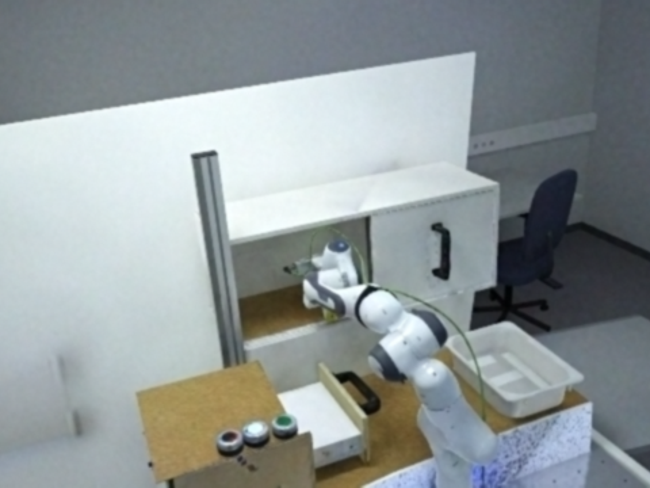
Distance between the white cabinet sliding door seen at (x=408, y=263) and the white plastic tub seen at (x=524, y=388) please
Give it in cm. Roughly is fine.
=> approx. 58cm
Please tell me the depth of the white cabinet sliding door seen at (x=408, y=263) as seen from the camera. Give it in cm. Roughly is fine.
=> approx. 234cm
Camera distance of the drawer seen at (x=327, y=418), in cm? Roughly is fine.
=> approx. 205cm
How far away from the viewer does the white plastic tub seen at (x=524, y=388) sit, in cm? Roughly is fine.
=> approx. 230cm
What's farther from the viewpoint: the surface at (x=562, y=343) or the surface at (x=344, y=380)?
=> the surface at (x=562, y=343)
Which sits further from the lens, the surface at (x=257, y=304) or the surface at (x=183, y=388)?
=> the surface at (x=257, y=304)
